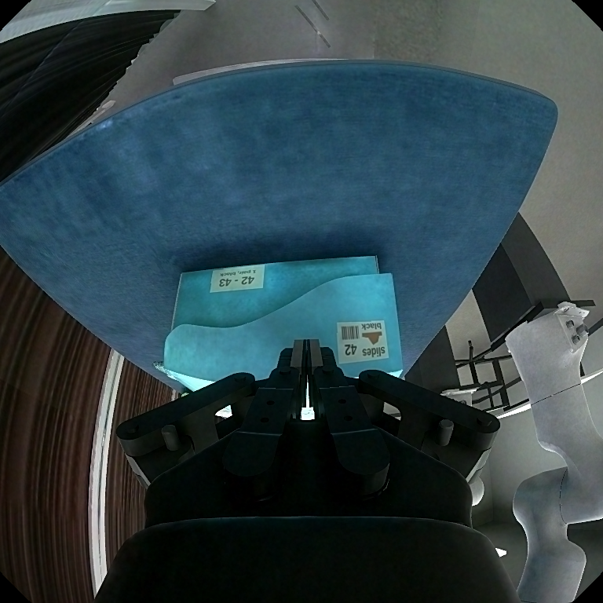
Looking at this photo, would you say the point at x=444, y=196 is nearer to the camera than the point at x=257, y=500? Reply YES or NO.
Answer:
NO.
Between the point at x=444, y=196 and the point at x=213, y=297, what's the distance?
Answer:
~22.1 centimetres.
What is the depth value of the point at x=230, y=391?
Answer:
~9.8 centimetres.
